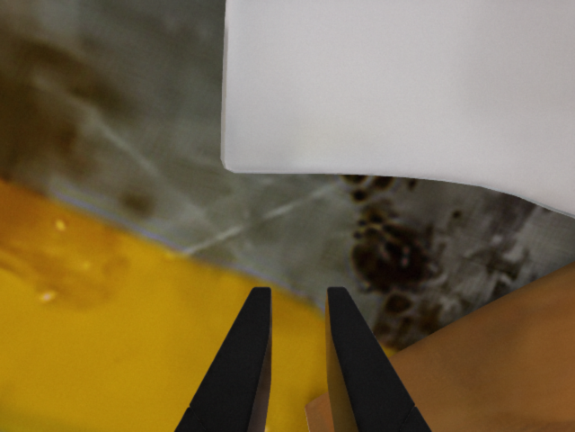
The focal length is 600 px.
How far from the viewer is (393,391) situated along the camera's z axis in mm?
105

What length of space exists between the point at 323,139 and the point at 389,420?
60 millimetres

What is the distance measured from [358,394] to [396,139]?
0.187 ft

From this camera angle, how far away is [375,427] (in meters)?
0.098

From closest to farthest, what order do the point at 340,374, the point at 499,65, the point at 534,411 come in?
1. the point at 340,374
2. the point at 499,65
3. the point at 534,411

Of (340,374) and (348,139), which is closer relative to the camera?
(340,374)

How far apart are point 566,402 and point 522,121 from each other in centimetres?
14.4

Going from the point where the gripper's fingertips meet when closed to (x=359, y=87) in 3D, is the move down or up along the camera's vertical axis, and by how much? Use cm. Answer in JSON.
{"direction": "up", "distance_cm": 4.6}

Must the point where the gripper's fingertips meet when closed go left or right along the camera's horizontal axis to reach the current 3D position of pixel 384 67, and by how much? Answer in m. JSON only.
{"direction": "right", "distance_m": 0.018}

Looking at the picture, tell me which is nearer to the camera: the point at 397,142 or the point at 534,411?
the point at 397,142

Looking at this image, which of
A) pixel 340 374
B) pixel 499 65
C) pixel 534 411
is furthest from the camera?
pixel 534 411

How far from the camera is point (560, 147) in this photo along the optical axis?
0.138m

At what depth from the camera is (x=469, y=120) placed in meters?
0.133

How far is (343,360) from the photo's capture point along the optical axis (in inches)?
4.36

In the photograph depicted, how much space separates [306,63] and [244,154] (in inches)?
0.92

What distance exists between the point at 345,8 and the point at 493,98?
0.125 feet

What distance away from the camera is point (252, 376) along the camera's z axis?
0.352ft

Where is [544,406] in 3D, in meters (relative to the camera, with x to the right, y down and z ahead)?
(0.100, 0.073, 0.234)

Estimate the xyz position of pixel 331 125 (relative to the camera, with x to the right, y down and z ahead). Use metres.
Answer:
(0.010, -0.020, 0.131)

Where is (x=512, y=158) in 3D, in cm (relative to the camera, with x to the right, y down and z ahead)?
(5.1, -1.3, 13.7)

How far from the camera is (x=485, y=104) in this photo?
0.133 meters

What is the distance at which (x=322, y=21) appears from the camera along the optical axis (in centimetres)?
12.5

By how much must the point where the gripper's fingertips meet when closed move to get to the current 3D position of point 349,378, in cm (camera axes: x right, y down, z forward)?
(0.8, 1.0, -2.8)

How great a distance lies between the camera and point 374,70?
0.422 ft

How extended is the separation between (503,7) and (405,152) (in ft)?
0.119

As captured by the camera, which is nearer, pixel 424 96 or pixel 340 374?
pixel 340 374

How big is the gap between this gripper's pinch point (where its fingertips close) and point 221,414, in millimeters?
39
